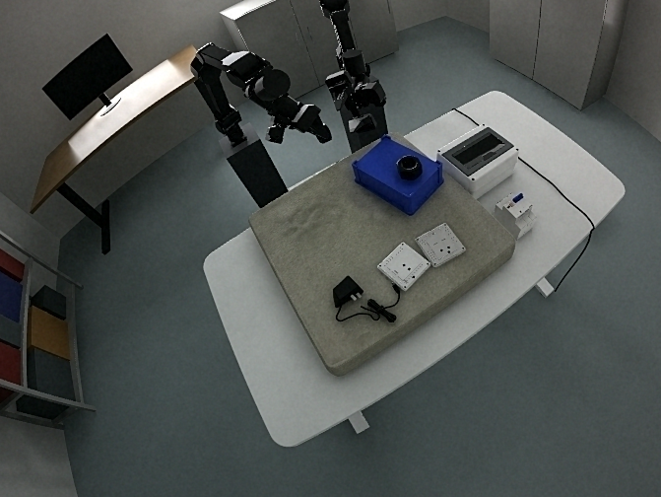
What's the range from the camera to the blue container at 371,168 in cm?
roughly 79.9 centimetres
Camera-to-black power adapter at 340,294 range in cm?
roughly 68.1 centimetres
If you measured straight from the white distribution box at 462,161 to the blue container at 371,168 with a ruler, what would you get in cm?
roughly 23.4 centimetres
Looking at this photo, what's the depth of the white distribution box at 462,161 in cm?
roughly 77.3 centimetres
Say which is more distant from the camera: the spot at 545,403 or the grey-beige rectangular slab at 317,223.
the spot at 545,403
Camera-to-spot at 125,100 range in cm?
roughly 182.5 centimetres
Where along the depth axis is the spot at 463,213, counting from the camera in cm?
roughly 74.0 centimetres
How far is the white socket panel at 438,251 from the grey-beige rectangular slab at 317,223 in cm?
roughly 30.7 centimetres
